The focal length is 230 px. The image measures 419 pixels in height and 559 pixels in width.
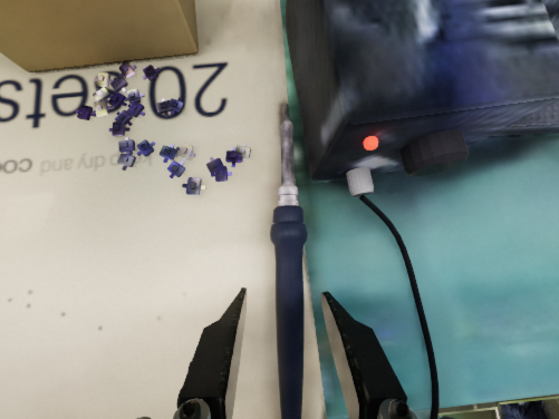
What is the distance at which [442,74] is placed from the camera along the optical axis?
0.278ft

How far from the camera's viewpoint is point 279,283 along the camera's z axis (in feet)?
0.427

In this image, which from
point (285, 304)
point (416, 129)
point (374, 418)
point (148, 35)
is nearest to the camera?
point (374, 418)

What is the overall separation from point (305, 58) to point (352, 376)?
0.481ft

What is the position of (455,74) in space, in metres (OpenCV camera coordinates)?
(0.063, -0.048, 0.085)

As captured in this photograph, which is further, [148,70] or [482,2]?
[148,70]

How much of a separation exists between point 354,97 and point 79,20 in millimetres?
168

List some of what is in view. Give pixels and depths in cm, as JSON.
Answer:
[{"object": "dark blue soldering iron", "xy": [290, 353], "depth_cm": 12.4}]

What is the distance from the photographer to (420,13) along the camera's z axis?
89 millimetres

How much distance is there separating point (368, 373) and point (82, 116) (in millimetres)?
217

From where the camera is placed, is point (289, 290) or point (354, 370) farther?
point (289, 290)

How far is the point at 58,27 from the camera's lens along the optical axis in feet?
0.444

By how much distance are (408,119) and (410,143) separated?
0.027 meters

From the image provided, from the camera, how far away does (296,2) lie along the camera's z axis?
130 millimetres

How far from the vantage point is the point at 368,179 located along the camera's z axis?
138mm

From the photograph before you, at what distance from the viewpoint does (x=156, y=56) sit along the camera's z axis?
16.4 centimetres

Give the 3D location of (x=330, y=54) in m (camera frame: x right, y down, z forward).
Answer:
(0.019, -0.058, 0.088)

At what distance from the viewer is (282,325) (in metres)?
0.126
